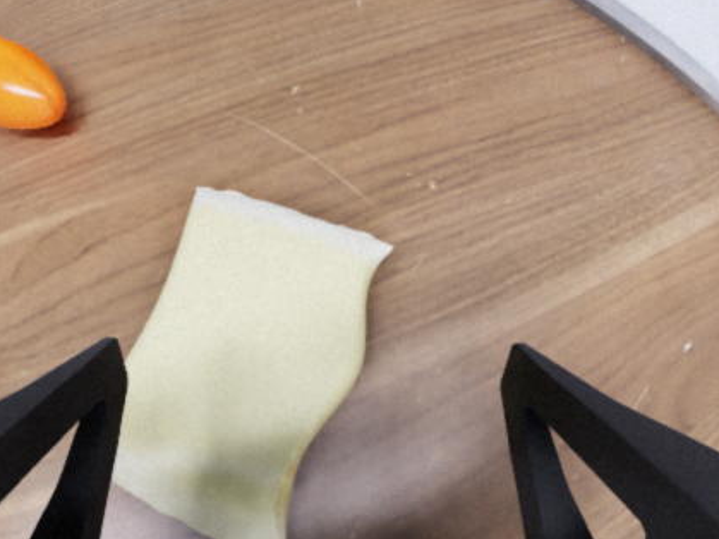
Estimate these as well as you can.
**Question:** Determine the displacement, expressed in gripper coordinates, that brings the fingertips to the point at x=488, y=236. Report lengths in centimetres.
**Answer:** 6.9 cm right, then 1.9 cm down, then 9.3 cm forward.

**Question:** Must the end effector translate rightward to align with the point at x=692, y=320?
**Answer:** Yes.

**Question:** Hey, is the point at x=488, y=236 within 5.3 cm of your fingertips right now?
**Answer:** No.

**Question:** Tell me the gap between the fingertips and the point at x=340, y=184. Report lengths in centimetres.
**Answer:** 10.9 cm.

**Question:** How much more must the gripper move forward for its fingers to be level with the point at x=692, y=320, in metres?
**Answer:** 0.065 m.

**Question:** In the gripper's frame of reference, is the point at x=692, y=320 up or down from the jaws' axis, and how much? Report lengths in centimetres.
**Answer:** 4.7 cm down.

